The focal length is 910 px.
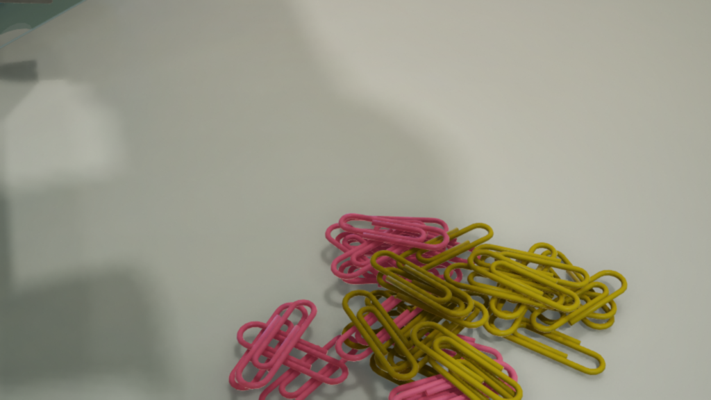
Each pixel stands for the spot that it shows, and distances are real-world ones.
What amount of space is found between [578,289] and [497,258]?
0.069 feet

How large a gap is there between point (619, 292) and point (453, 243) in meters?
0.04

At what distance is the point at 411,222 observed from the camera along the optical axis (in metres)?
0.25

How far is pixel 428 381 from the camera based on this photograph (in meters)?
0.20

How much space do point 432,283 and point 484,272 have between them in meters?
0.01

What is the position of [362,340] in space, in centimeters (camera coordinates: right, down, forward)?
(0.2, 3.2, 20.6)

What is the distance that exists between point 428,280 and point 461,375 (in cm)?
2.9

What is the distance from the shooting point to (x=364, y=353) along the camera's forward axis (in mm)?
203

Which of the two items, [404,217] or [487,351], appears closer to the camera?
[487,351]

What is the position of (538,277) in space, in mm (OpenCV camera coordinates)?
(44, 18, 217)

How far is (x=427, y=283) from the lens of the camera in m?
0.22

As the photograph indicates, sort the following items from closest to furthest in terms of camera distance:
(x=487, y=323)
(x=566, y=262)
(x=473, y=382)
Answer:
1. (x=473, y=382)
2. (x=487, y=323)
3. (x=566, y=262)

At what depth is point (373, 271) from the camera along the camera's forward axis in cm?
22.6

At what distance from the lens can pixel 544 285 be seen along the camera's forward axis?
216 millimetres

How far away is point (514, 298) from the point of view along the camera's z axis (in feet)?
0.70

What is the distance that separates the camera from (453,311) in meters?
0.21
